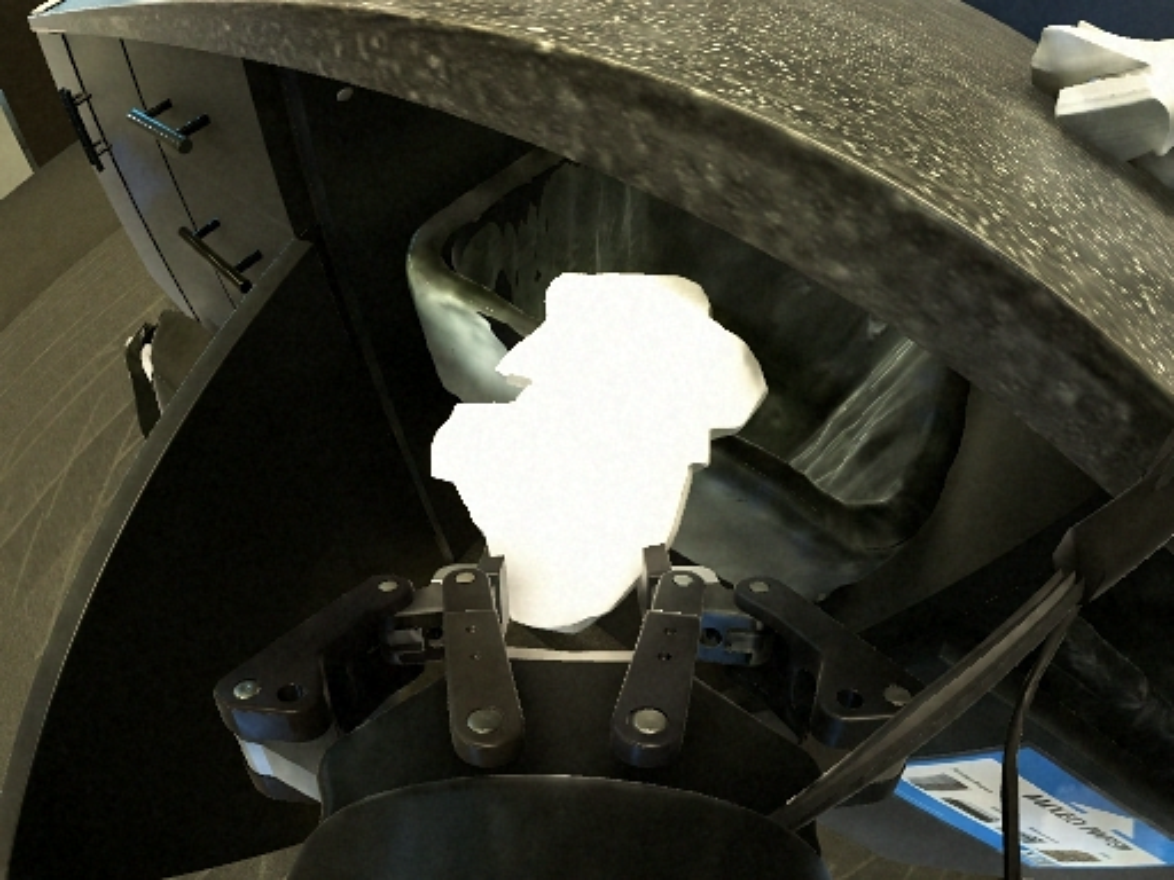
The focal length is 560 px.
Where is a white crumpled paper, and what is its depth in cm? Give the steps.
Location: (638, 347)
Edges: (502, 554), (705, 293)
Size in pixels = sqrt((705 - 502)**2 + (554 - 293)**2) = 331 px
Actual size ~ 9.8 cm
Depth = focal length * actual size / size in pixels = 560 * 9.8 / 331 = 16.6 cm
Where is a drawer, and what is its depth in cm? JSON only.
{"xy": [214, 124], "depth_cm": 30.4}
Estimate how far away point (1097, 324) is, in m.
0.083
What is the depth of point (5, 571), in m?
0.774
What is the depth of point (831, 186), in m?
0.107
